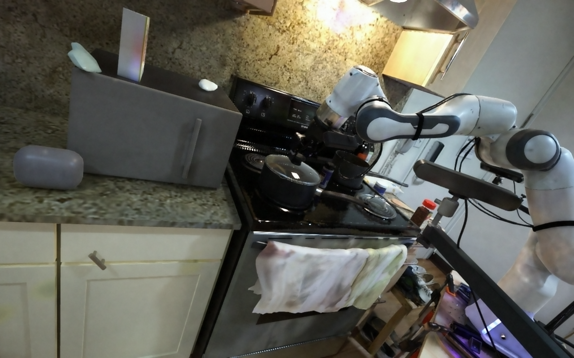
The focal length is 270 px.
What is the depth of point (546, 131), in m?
0.641
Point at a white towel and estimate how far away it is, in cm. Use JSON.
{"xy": [277, 282], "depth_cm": 84.1}
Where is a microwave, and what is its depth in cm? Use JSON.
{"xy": [164, 147], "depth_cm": 80.2}
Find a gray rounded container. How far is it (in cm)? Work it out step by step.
Location: (43, 159)
Endpoints: (46, 187), (49, 147)
Span in the image = sqrt((49 - 46)^2 + (187 - 147)^2) = 40 px
True span: about 10.0 cm
Distance = focal length * true span / span in the image = 270 * 10.0 / 40 = 67.5 cm
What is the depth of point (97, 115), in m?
0.700
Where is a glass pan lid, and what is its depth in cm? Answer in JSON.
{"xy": [308, 177], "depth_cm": 86.7}
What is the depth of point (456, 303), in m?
0.986
